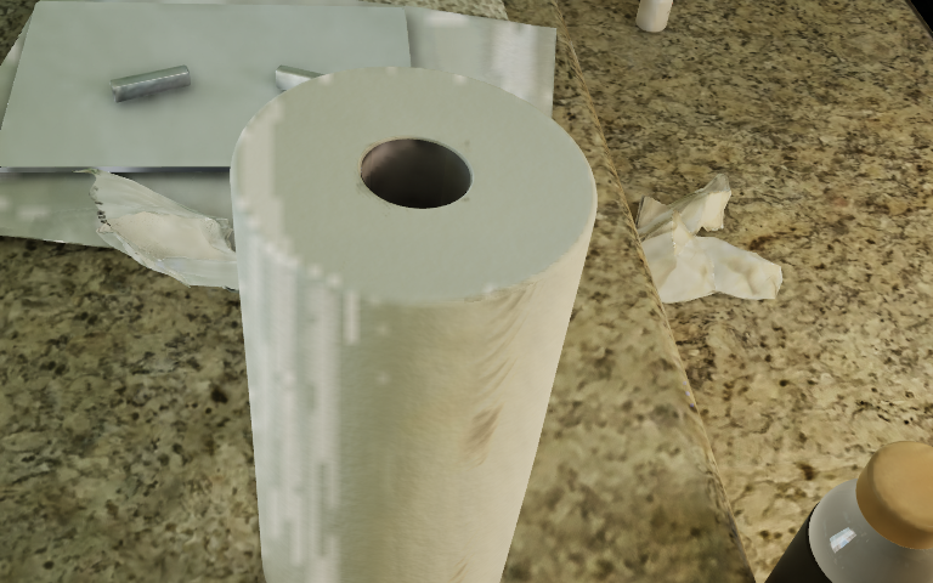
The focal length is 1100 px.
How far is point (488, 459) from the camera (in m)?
0.446
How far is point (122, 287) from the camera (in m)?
0.719
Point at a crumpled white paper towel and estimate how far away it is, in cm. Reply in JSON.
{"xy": [143, 214], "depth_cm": 67.8}
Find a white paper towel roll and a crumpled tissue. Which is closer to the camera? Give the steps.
White paper towel roll: at (448, 225), depth ≈ 38.5 cm
Crumpled tissue: at (677, 225), depth ≈ 94.6 cm
Depths: 38.5 < 94.6
Closer: white paper towel roll
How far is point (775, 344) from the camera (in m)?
0.893
